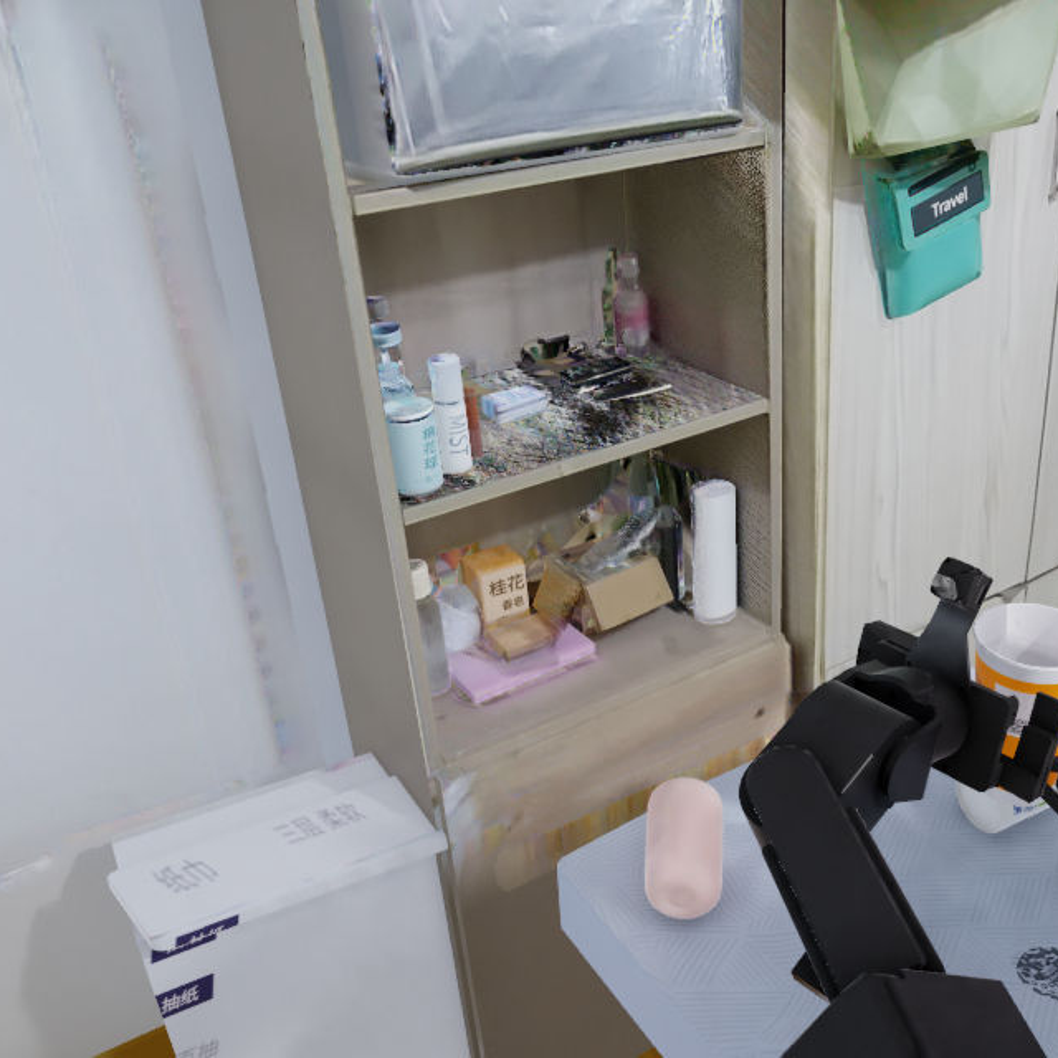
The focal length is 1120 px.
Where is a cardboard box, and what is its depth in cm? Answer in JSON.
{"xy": [610, 595], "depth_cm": 141.0}
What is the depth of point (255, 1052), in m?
1.282
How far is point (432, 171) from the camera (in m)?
0.982
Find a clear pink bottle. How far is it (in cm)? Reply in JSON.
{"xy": [624, 321], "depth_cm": 142.8}
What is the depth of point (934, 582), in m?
0.682
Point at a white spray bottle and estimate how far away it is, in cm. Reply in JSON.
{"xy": [455, 414], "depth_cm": 111.7}
